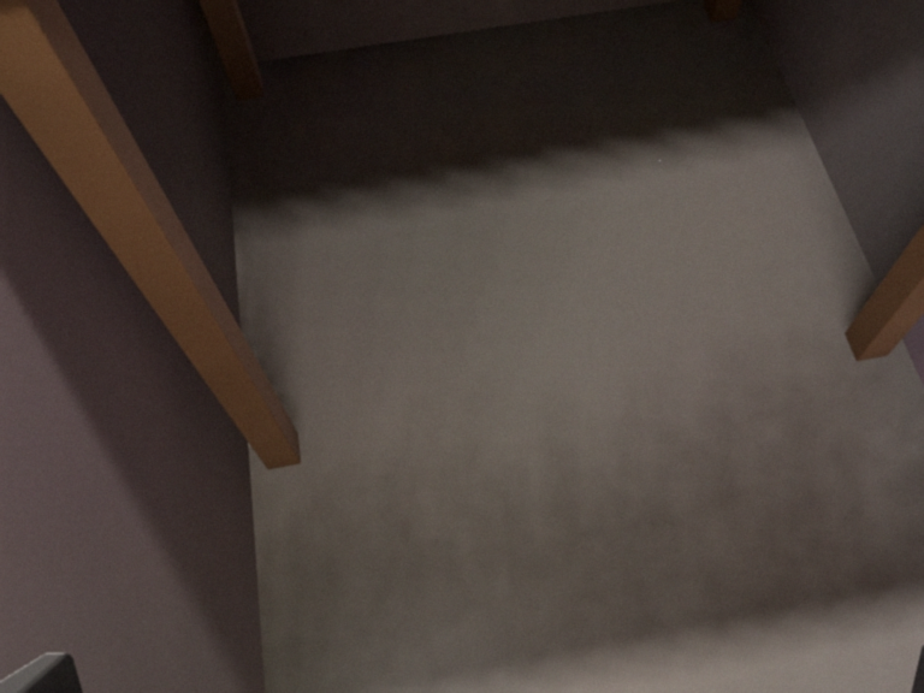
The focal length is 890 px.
required lateral move for pixel (46,572)	left
tool tip to pixel (31,498)	44.6 centimeters
jaw tip to pixel (10,404) distance	44.3 centimeters
camera depth of pixel (46,572)	48.4 centimeters
